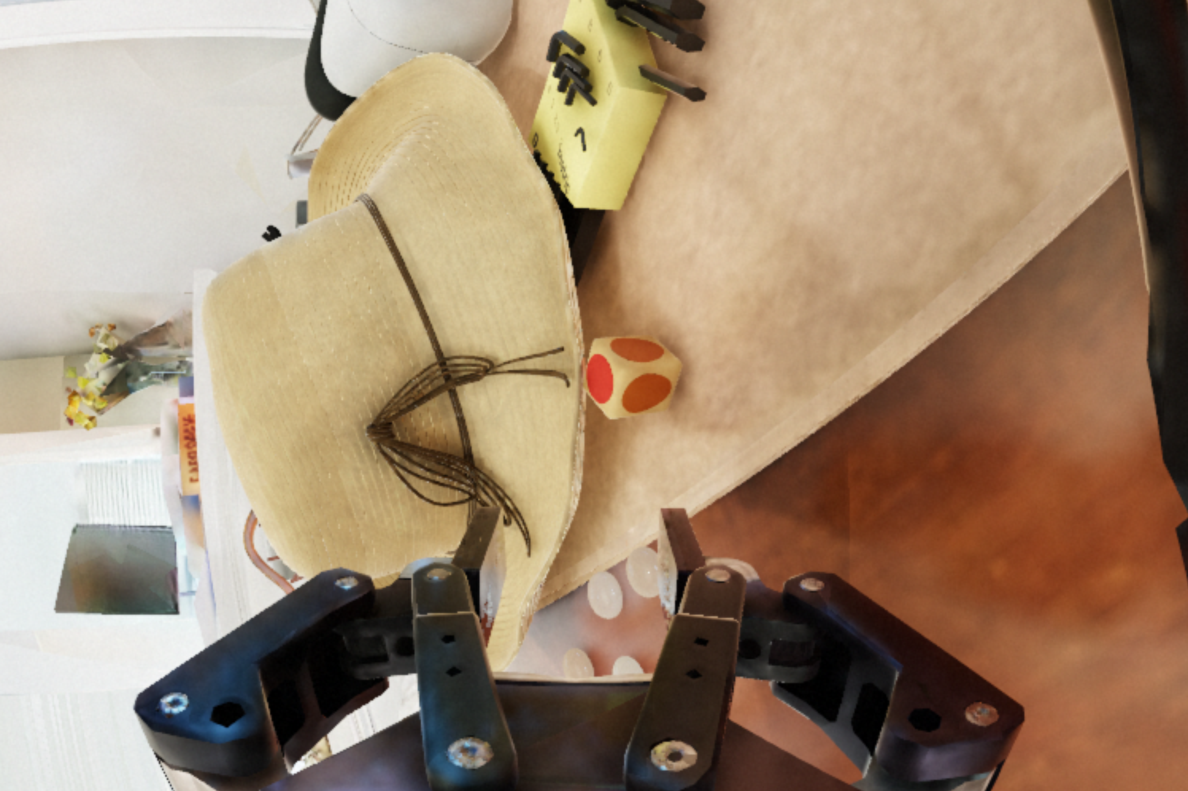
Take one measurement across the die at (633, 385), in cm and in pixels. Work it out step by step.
True size: about 2.6 cm
Endpoints: (630, 337), (635, 415)
Apparent size = sqrt((635 - 630)^2 + (415 - 337)^2) = 78 px
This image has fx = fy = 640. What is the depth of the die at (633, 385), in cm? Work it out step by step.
Depth = focal length * true size / apparent size = 640 * 2.6 / 78 = 21.3 cm
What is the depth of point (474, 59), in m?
0.300
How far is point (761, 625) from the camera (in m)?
0.115
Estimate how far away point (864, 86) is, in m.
0.137
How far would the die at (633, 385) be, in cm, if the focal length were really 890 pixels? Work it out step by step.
Depth = focal length * true size / apparent size = 890 * 2.6 / 78 = 29.7 cm
